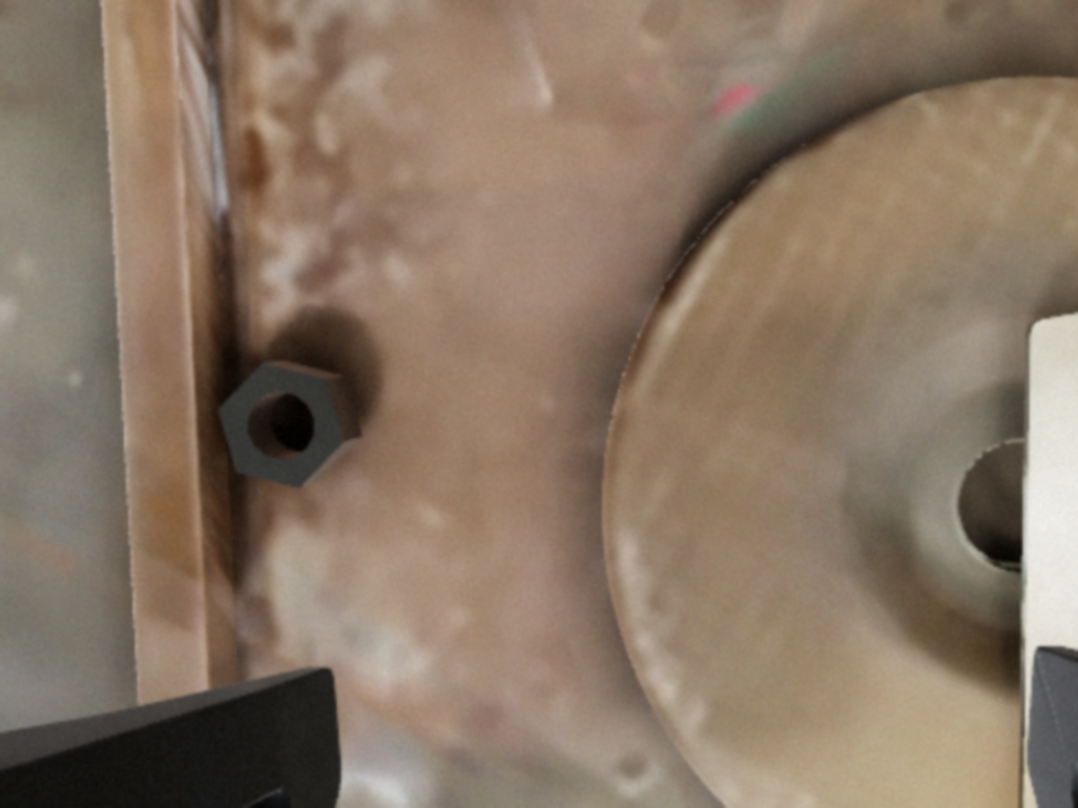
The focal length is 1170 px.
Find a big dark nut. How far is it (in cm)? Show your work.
Pixel: (251, 459)
Edge pixels: (228, 441), (353, 405)
Size in pixels = sqrt((353 - 228)^2 + (441 - 405)^2) = 130 px
Actual size: about 2.1 cm
Distance = focal length * actual size / size in pixels = 1170 * 2.1 / 130 = 18.9 cm
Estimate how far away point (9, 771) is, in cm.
7.0
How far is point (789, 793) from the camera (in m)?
0.197
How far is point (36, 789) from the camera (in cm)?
7.3
